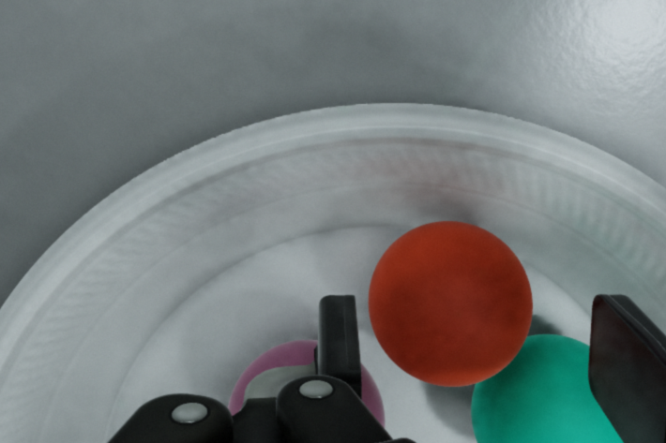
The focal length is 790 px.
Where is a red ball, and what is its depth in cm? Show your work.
Location: (430, 303)
Edges: (450, 221), (450, 386)
Span in pixels = 386 - 221 = 165 px
Actual span ~ 3.8 cm
Depth = focal length * actual span / span in pixels = 790 * 3.8 / 165 = 18.2 cm
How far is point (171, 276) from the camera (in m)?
0.20
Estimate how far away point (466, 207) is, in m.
0.20
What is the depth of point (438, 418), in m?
0.22
